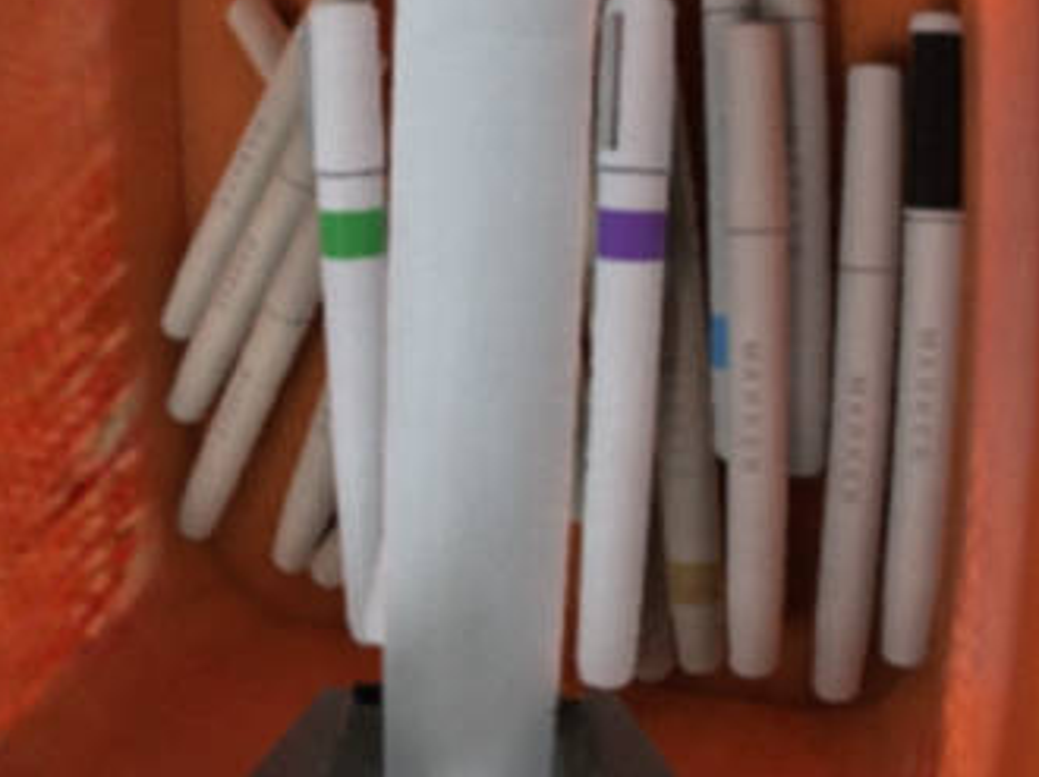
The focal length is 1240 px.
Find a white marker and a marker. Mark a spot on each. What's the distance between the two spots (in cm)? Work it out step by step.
White marker: pixel (486, 174), depth ~ 7.5 cm
Marker: pixel (930, 419), depth ~ 22.4 cm
Difference in the image plane ~ 8.4 cm
Depth difference = 22.4 - 7.5 = 14.9 cm
Straight-line distance = sqrt(difference in the image plane**2 + depth difference**2) = sqrt(8.4**2 + 14.9**2) = 17.1 cm
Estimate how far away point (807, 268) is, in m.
0.229
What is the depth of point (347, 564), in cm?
27.3
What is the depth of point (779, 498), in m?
0.235
